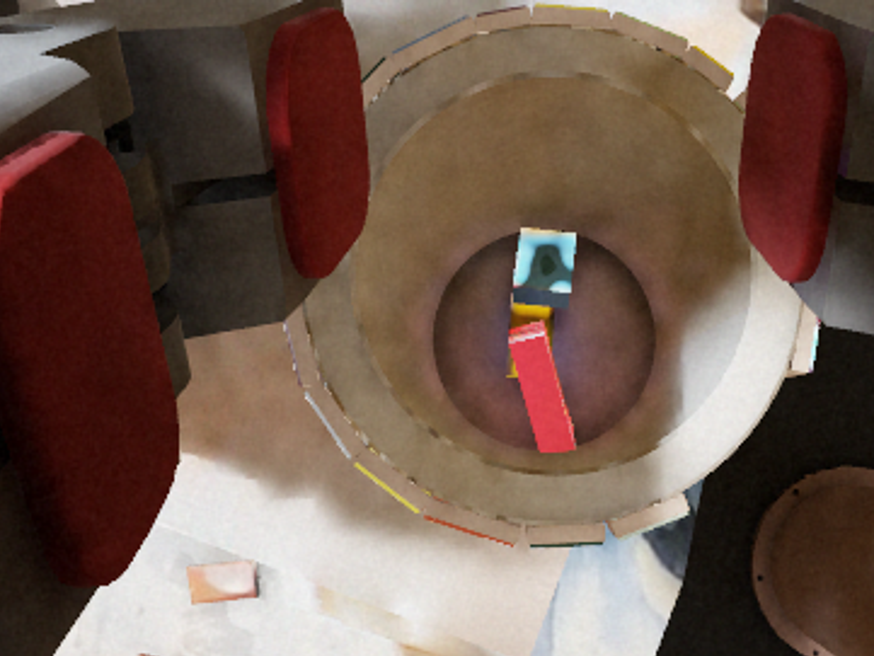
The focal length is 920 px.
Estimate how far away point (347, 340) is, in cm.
17.3
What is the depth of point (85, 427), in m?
0.063
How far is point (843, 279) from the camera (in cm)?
11.0
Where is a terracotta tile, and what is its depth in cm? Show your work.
Location: (231, 584)
Edge pixels: (189, 585), (258, 577)
Size in pixels = √((258 - 189)² + (585 - 577)²) = 69 px
Physical size ≈ 2.3 cm
Distance = focal length · physical size / size in pixels = 920 · 2.3 / 69 = 30.7 cm
